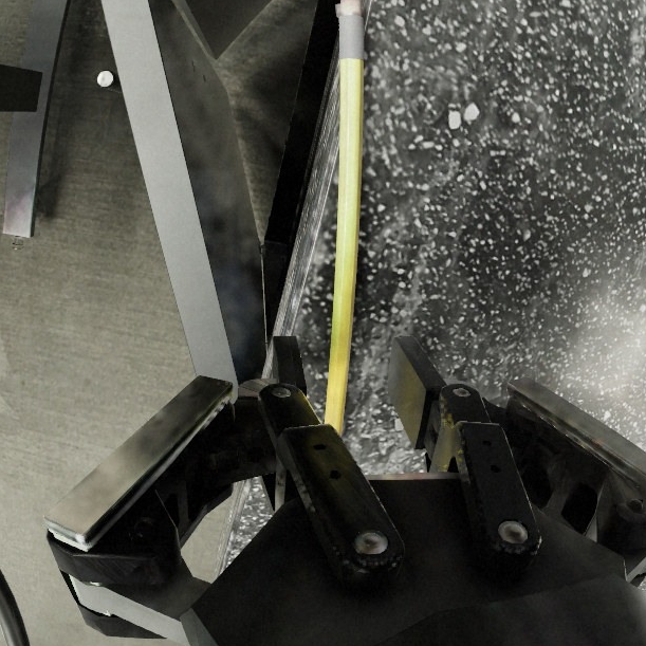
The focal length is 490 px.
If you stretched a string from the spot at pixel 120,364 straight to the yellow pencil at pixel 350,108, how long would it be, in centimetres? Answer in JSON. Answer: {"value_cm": 107.6}
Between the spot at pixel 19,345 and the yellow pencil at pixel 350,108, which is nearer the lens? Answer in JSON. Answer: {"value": "yellow pencil at pixel 350,108"}
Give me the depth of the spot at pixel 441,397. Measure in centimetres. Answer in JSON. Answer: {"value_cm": 12.9}
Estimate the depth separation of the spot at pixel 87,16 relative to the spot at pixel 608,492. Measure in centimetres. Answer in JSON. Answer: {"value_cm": 70.1}
